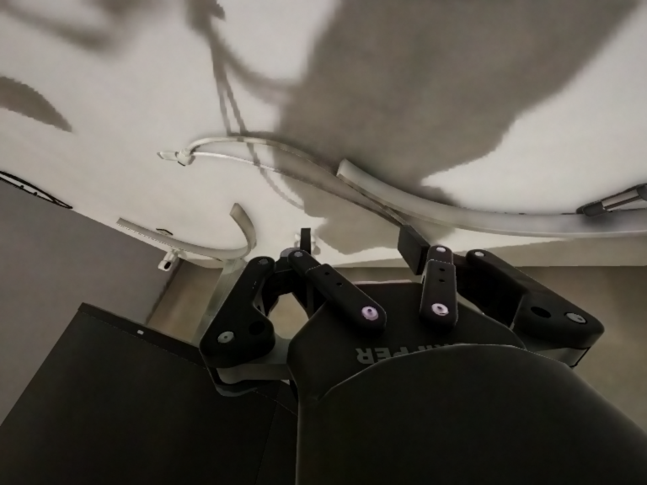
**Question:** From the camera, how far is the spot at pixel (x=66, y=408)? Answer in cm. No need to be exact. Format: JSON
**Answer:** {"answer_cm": 36}

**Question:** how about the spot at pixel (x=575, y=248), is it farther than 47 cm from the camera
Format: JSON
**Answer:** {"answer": false}

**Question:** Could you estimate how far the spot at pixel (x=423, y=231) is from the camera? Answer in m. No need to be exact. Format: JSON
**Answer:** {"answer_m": 0.26}

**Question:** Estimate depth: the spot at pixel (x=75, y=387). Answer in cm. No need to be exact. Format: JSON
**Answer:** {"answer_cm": 38}

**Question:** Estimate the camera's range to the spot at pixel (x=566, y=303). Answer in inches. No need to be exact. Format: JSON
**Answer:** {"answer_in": 3}

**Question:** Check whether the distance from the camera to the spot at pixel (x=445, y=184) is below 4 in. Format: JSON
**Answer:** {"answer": false}

